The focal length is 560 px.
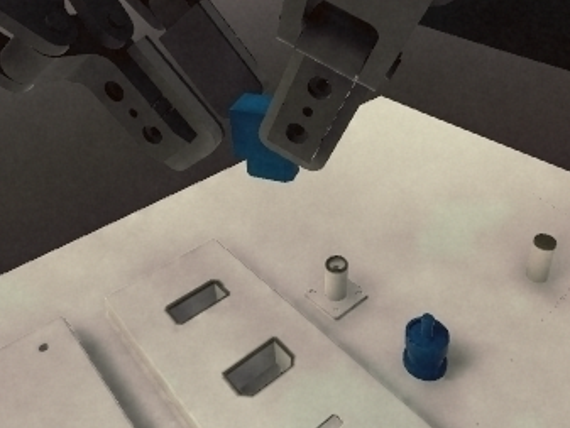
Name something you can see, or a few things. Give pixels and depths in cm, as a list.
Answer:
- small blue stepped cylinder (430,364): 18.6 cm

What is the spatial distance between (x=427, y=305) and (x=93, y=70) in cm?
14.3

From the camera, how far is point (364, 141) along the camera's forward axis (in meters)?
0.31

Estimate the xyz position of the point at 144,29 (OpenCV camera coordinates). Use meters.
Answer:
(-0.130, -0.171, 0.491)

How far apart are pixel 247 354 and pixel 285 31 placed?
11.3 cm

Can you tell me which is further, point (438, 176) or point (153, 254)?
point (438, 176)

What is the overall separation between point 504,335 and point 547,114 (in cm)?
18.5

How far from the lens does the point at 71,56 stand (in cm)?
13.4

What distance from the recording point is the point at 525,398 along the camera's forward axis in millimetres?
184

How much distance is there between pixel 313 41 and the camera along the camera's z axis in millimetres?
112

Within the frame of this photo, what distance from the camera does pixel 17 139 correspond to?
0.34 m

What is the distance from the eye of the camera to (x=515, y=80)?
372 mm

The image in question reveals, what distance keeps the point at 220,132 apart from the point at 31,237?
148 millimetres

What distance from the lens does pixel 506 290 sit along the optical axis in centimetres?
21.9

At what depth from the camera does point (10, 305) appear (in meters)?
0.22

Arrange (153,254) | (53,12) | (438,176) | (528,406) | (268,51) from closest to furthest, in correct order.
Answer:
1. (53,12)
2. (528,406)
3. (153,254)
4. (438,176)
5. (268,51)

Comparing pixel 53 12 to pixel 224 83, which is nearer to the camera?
pixel 53 12

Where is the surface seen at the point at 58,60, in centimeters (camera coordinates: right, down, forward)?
(-5.7, -3.9, 13.2)
